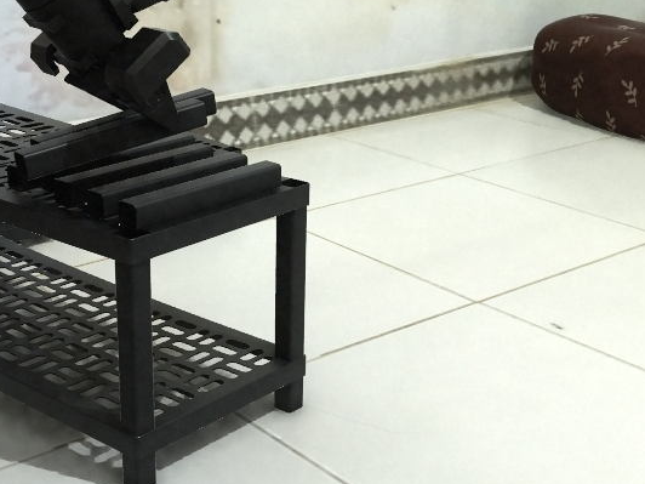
<question>Which has the larger depth value, point x=57, y=112 or point x=592, y=470?</question>
<answer>Point x=57, y=112.</answer>
<question>What distance is there between the black bar at pixel x=27, y=158 and point x=153, y=169 in cm?</question>
<answer>Roughly 14.3 cm.</answer>
<question>What's the distance from my viewpoint to point x=531, y=126 in cm?</question>
<answer>Roughly 222.5 cm.</answer>
<question>I'd like the distance from the camera to the black bar at pixel x=27, y=158. Give it in cm.</question>
<answer>Roughly 86.4 cm.</answer>
<question>What's the as-the-crow-flies distance from point x=592, y=470 to point x=57, y=112 in cm?</question>
<answer>Roughly 107.8 cm.</answer>
<question>For this image, determine the depth of point x=377, y=386. Give it in cm.</question>
<answer>Roughly 113.2 cm.</answer>
<question>Tell me the distance between the camera and point x=153, y=169. Give it in cm.</question>
<answer>Roughly 98.1 cm.</answer>
<question>How far is point x=251, y=428 from where the picture was taken in cm?</question>
<answer>Roughly 104.1 cm.</answer>
